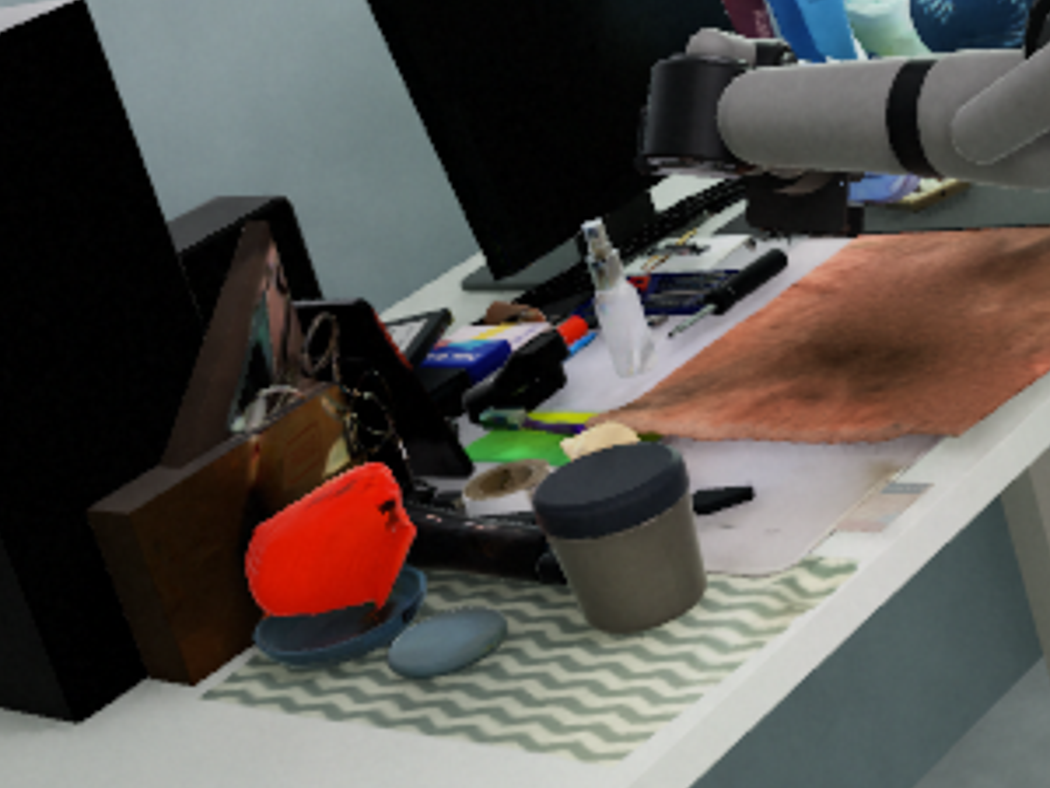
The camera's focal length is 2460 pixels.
| the red-orange toy at column 313, row 534 grip opening | 0.1 m |
| farther object (the tumbler at column 652, row 593 | the orange-brown cloth at column 974, row 299) | the orange-brown cloth |
| camera depth of the red-orange toy at column 313, row 534 | 1.4 m |
